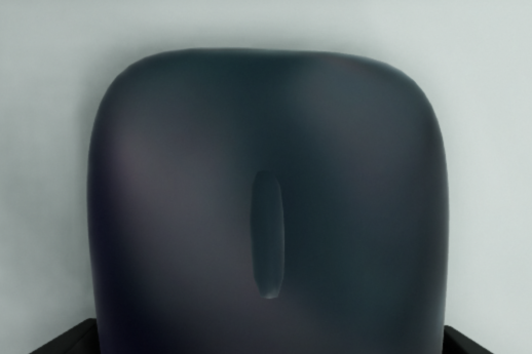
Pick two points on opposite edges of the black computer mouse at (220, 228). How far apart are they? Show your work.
Physical size ~ 6.2 cm
Edge pixels: (87, 228), (449, 228)
Size in the image = 449 - 87 = 362 px
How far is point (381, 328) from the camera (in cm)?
8.6
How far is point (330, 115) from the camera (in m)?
0.079
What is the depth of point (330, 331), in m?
0.084
